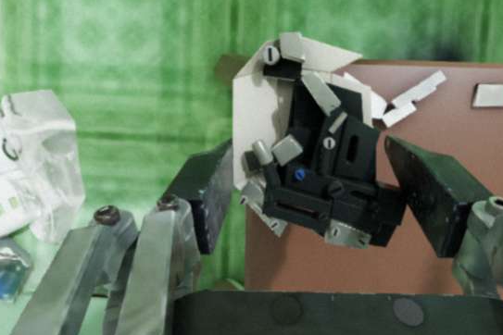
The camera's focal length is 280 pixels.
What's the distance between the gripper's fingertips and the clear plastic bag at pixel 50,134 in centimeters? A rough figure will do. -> Approx. 36 cm.
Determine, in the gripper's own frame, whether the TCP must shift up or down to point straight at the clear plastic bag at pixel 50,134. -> Down.
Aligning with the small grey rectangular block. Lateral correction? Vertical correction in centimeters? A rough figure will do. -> Right by 12 cm, up by 0 cm.
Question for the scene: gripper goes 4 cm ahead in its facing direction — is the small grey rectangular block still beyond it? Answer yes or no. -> Yes.
